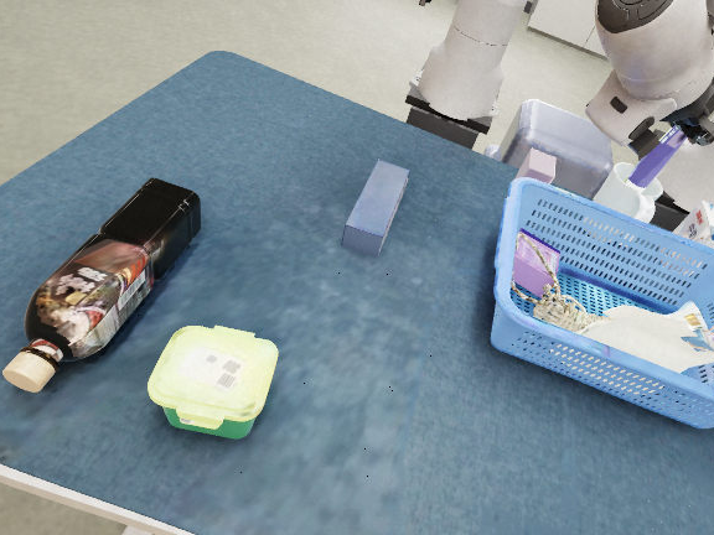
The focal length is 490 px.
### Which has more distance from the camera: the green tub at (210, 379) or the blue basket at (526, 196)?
My answer is the blue basket.

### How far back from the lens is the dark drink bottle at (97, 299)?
Around 451 mm.

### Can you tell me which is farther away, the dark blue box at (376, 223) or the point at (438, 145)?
The point at (438, 145) is farther.

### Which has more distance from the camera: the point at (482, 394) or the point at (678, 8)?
The point at (482, 394) sits farther back.

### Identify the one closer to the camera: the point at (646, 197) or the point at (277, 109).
That would be the point at (646, 197).

